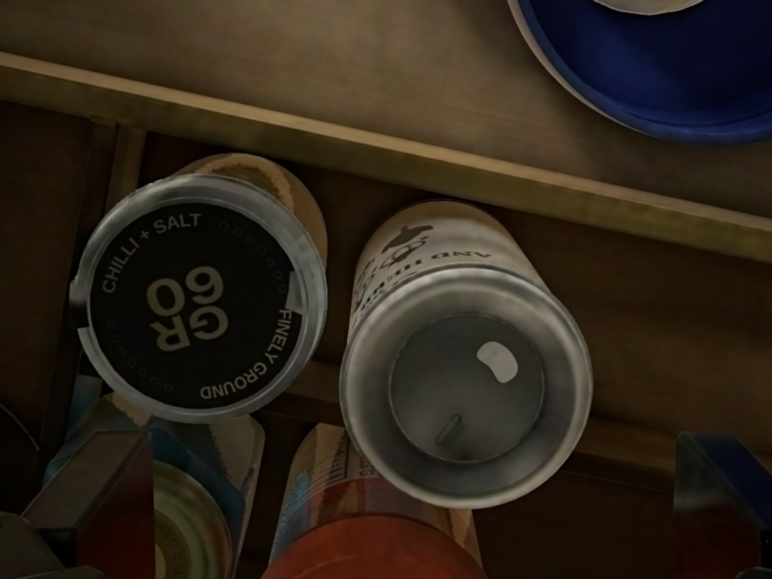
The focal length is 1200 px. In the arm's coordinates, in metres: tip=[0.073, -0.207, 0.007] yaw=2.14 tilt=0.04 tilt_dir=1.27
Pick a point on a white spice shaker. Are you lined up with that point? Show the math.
White spice shaker: pixel (468, 426)
Where the gripper would land: (399, 351)
Offset right in the image ~ 0.014 m
Offset up in the image ~ -0.016 m
Image right, in the arm's axes = (cos(yaw), sin(yaw)) = (cos(2.14), sin(2.14)) = (-0.539, 0.842)
Image up, in the arm's axes = (-sin(yaw), cos(yaw)) = (-0.842, -0.539)
Move = offset right * image right + offset up * image up = 0.014 * (-0.539, 0.842) + (-0.016) * (-0.842, -0.539) = (0.006, 0.020) m
Target = tip + move = (0.073, -0.207) + (0.006, 0.020) = (0.079, -0.187) m
Length of the move = sqrt(0.006**2 + 0.020**2) = 0.021 m
Lined up (within 0.02 m)? 0.021 >= 0.02, so no
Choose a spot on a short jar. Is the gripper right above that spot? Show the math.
Short jar: pixel (181, 329)
Where the gripper would land: (399, 351)
Offset right in the image ~ -0.046 m
Offset up in the image ~ 0.000 m
Image right, in the arm's axes = (cos(yaw), sin(yaw)) = (cos(2.14), sin(2.14)) = (-0.539, 0.842)
Image up, in the arm's axes = (-sin(yaw), cos(yaw)) = (-0.842, -0.539)
Move = offset right * image right + offset up * image up = -0.046 * (-0.539, 0.842) + 0.000 * (-0.842, -0.539) = (0.025, -0.039) m
Target = tip + move = (0.073, -0.207) + (0.025, -0.039) = (0.098, -0.246) m
Length of the move = sqrt(0.025**2 + (-0.039)**2) = 0.046 m
Lined up (within 0.02 m)? 0.046 >= 0.02, so no
